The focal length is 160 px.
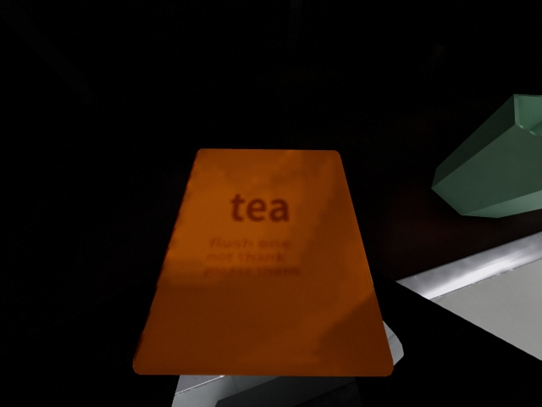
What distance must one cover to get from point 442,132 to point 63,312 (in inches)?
17.60

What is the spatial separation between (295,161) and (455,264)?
0.574ft

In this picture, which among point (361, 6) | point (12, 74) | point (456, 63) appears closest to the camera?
point (12, 74)

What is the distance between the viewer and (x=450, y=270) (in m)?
0.140

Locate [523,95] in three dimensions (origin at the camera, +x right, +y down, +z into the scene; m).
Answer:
(0.201, -0.086, 0.130)

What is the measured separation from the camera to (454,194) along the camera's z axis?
164mm

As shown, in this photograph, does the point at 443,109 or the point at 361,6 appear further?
the point at 361,6

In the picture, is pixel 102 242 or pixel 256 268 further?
pixel 102 242

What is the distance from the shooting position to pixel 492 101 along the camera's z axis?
26.2 centimetres

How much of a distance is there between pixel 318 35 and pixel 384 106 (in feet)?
0.604

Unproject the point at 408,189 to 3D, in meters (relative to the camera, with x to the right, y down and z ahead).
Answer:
(0.152, -0.015, 0.181)

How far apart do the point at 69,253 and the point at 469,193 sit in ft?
1.212

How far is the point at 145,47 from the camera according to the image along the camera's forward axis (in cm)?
25.3

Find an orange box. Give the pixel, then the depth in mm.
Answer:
(281, 309), 56 mm

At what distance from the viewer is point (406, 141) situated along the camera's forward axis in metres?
0.217

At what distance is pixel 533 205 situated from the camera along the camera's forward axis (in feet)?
0.446

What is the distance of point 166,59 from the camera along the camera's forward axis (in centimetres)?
27.1

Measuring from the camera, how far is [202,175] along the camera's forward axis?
0.082 m
